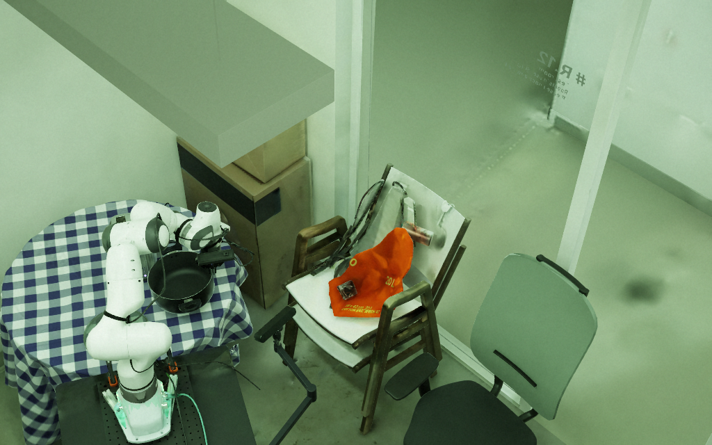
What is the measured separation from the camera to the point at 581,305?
3.29 metres

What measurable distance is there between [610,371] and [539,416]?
1.434 feet

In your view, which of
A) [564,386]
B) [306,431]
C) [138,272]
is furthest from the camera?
[306,431]

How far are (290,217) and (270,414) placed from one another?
888mm

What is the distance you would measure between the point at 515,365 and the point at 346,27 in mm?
1453

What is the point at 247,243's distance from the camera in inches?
171.38

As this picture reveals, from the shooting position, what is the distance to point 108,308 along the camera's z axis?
2.88 meters

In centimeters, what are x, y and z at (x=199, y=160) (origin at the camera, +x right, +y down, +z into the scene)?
(-70.6, -27.7, 427.3)

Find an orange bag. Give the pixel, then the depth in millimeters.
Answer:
(380, 277), 3897 millimeters

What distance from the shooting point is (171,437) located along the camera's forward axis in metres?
3.10

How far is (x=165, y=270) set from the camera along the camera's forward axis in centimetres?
369.0

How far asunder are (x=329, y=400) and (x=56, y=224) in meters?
1.41

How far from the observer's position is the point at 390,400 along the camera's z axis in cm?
425.4

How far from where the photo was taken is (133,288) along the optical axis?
287.8 centimetres

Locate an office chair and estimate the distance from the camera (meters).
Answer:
[551,306], 3.406 meters

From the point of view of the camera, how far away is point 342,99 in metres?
3.93

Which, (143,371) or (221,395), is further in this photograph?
(221,395)

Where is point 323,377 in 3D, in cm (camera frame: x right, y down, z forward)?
(-14.8, 70.9, 433.1)
